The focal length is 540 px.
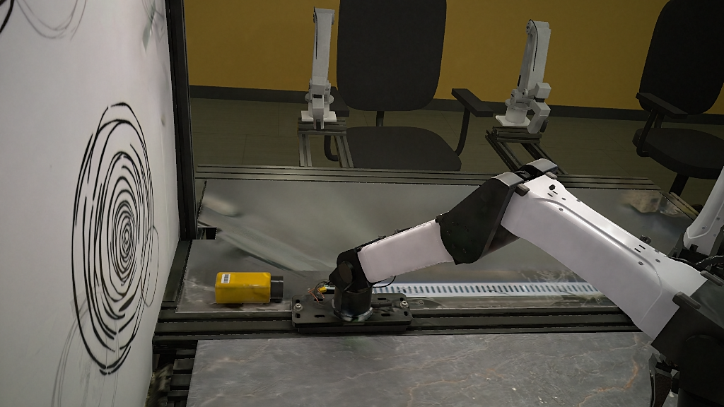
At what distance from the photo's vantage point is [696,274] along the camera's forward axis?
1.568 ft

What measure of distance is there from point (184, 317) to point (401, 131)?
164.8cm

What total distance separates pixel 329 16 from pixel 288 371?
3.035 ft

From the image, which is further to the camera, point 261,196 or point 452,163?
point 452,163

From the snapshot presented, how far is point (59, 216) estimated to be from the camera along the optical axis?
456 millimetres

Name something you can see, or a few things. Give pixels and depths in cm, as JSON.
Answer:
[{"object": "yellow bottle", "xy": [242, 284], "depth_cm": 90.0}]

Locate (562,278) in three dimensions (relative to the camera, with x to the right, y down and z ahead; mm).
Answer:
(402, 150, 1074)

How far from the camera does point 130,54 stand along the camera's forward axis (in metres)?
0.669

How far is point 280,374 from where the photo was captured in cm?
80.2

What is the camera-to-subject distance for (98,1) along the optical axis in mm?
551

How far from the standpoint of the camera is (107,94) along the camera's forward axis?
1.906 feet

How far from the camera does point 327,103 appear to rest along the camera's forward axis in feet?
4.953

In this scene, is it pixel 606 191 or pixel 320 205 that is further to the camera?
pixel 606 191

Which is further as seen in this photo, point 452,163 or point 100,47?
point 452,163

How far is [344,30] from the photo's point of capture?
2.167 metres

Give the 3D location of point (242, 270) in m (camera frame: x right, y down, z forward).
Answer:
(-0.221, 0.124, 0.995)

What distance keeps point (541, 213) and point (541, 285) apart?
56.1 centimetres

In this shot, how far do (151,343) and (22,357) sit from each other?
45.2cm
